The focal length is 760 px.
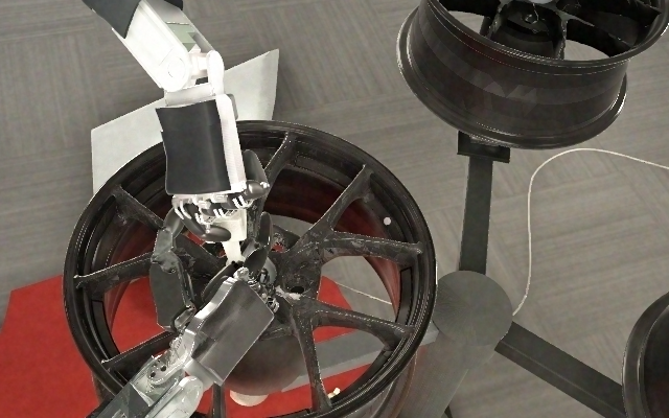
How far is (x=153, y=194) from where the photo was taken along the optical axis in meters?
1.029

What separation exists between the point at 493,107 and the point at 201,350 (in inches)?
31.26

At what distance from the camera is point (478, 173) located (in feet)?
4.991

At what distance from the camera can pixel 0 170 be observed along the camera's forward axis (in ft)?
7.263

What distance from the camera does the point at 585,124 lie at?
1.368 meters

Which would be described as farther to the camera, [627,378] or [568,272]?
[568,272]

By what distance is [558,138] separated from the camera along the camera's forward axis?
135.3 centimetres

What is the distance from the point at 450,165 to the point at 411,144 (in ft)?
0.464

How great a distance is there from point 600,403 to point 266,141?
70.3 cm

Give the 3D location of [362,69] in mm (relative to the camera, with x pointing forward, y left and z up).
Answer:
(2633, -95, 480)

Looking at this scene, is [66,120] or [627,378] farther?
[66,120]

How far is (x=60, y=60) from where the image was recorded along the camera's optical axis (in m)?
2.504

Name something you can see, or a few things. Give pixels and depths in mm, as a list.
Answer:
- black wheel [481,105]: 1323 mm

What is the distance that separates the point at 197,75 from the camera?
674mm

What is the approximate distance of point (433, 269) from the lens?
934 millimetres

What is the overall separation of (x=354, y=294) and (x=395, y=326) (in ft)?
3.961

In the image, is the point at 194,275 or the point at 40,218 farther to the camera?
the point at 40,218

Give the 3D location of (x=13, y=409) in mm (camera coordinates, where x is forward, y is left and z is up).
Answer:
(1568, 659, -410)
